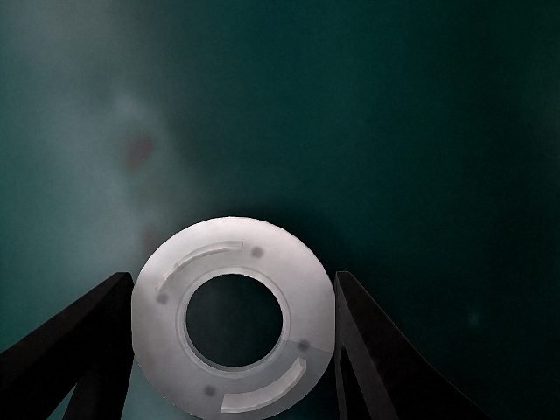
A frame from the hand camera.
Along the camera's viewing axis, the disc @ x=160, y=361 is 3 inches out.
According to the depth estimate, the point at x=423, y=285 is 4 inches from the camera.
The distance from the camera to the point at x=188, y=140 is 4 inches.
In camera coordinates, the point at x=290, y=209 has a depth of 4 inches.
